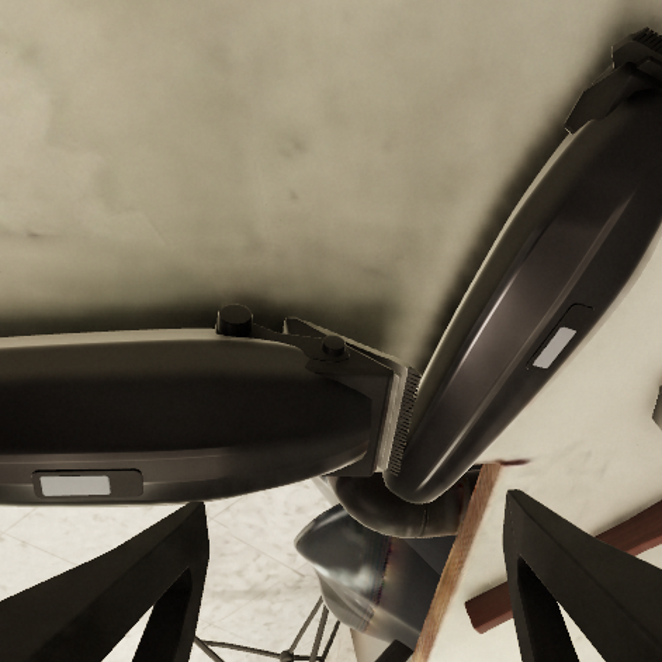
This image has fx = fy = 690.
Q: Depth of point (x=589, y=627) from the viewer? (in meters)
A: 0.093 m
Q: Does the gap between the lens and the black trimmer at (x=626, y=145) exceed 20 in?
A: nope
